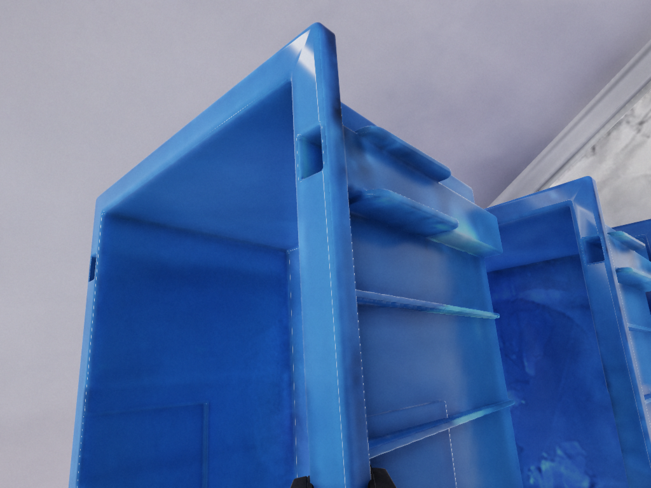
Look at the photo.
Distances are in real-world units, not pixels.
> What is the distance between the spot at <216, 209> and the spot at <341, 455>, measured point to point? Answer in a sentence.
The spot at <341, 455> lies at a distance from the spot at <216, 209> of about 0.142 metres.
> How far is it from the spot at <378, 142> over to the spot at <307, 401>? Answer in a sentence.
distance from the spot at <378, 142> to the spot at <307, 401> is roughly 0.068 metres
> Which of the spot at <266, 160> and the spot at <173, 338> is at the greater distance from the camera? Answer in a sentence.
Depth comparison of the spot at <266, 160> and the spot at <173, 338>: the farther is the spot at <173, 338>.
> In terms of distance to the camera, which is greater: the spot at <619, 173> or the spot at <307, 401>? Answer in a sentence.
Comparing how far the spot at <619, 173> and the spot at <307, 401> are from the camera, the farther is the spot at <619, 173>.
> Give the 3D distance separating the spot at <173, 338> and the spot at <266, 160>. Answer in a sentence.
In the real scene, the spot at <173, 338> and the spot at <266, 160> are separated by 0.105 metres, point to point.
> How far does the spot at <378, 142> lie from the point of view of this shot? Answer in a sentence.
The spot at <378, 142> is at a depth of 0.114 metres.
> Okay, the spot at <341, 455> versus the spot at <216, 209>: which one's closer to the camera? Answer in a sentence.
Looking at the spot at <341, 455> and the spot at <216, 209>, what sits nearer the lens is the spot at <341, 455>.
